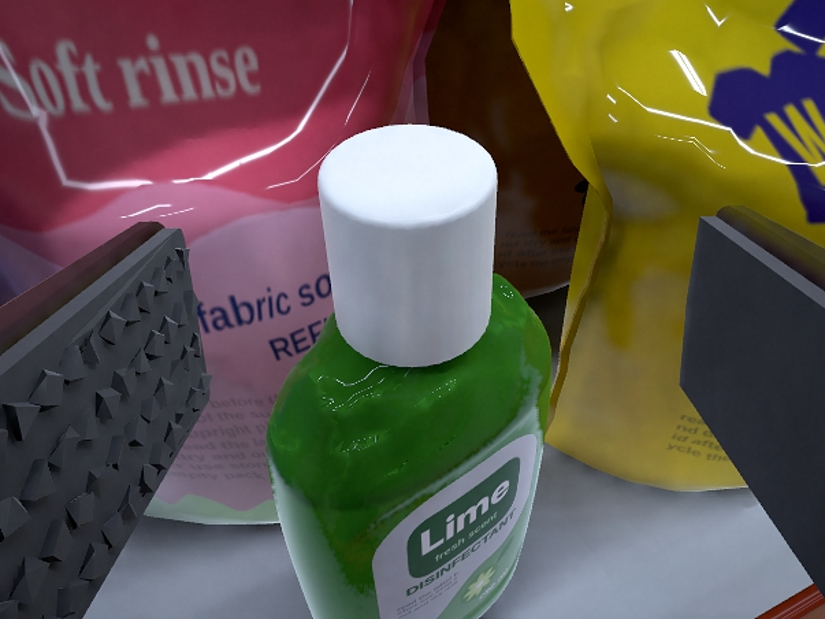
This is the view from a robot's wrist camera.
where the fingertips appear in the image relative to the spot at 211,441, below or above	above
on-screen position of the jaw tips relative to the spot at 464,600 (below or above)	above
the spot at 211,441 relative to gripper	0.068 m left / 0.082 m down / 0.090 m forward
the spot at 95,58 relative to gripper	0.075 m left / 0.028 m up / 0.074 m forward
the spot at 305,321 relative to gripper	0.036 m left / 0.040 m down / 0.085 m forward
